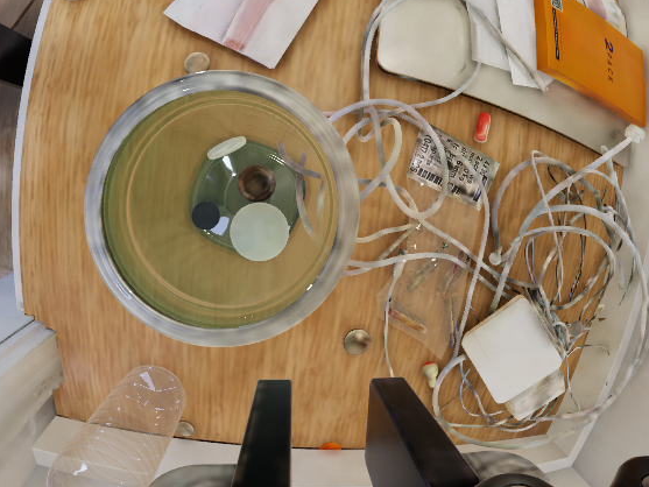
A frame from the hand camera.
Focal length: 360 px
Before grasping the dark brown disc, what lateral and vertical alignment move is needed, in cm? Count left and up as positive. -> [3.0, 7.4]
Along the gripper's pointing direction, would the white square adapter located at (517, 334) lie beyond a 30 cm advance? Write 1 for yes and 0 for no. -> 0
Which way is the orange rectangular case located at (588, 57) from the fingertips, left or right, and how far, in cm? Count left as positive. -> -26.4
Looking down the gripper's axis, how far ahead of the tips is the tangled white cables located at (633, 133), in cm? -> 16.3
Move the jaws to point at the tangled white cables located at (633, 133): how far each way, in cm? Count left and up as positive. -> [-31.5, 15.5]
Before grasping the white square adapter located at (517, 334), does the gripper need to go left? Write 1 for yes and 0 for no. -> 0
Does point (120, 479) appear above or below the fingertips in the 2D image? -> below
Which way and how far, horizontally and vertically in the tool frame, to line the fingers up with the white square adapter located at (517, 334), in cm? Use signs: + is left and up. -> [-17.9, -3.8]
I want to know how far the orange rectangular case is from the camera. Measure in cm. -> 20.1
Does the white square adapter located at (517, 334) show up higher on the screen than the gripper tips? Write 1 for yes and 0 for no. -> 1
